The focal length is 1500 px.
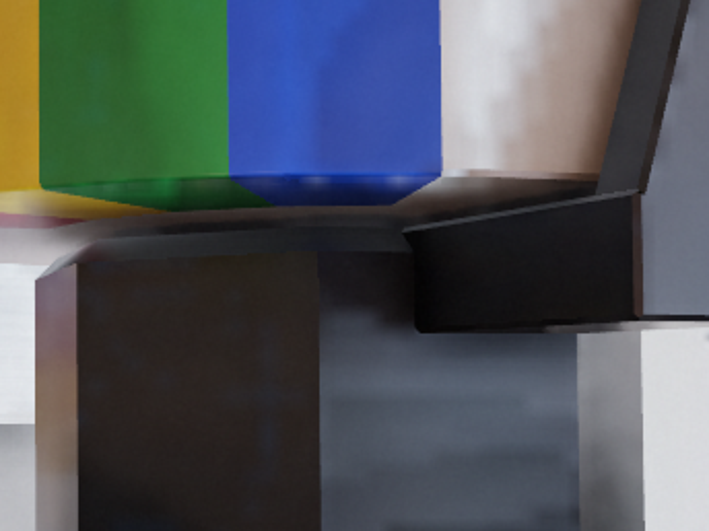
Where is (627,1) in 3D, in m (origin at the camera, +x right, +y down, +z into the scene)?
(0.013, -0.013, 0.074)

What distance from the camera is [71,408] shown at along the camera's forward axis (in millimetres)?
89

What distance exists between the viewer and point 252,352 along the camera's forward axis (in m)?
0.083

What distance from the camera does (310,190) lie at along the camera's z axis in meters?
0.075

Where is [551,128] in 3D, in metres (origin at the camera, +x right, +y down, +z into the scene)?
(0.009, -0.007, 0.072)

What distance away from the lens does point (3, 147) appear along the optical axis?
0.074 m

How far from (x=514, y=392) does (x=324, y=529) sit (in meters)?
0.014

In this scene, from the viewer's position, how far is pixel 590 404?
89 millimetres

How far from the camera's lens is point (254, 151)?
7.0cm

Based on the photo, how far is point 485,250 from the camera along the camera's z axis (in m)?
0.078

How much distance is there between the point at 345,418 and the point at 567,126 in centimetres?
2.0

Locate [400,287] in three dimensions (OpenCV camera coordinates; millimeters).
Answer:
(3, 1, 83)

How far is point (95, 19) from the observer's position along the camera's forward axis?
7.3cm

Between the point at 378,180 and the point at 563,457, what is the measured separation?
0.076 ft

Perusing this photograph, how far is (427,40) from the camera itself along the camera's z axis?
2.79 inches
